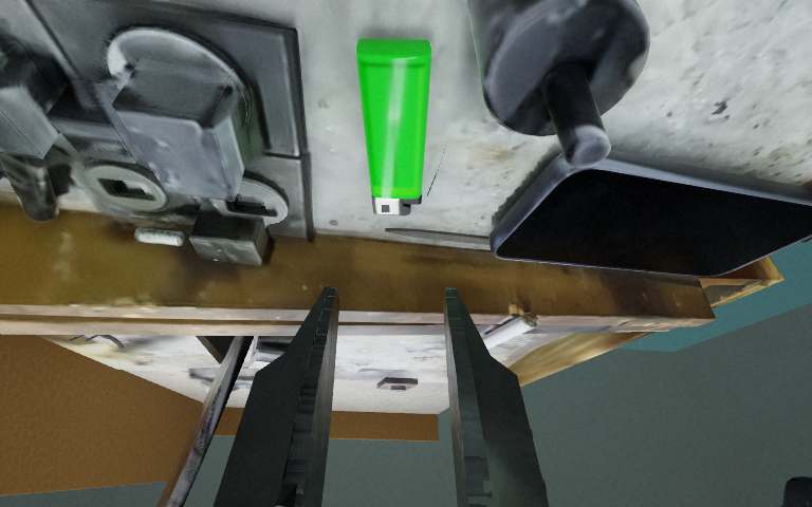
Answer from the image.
What's the green lighter's width? In centimeters, please. A rough figure will do. Tell me briefly.
I'd estimate 2 centimetres.
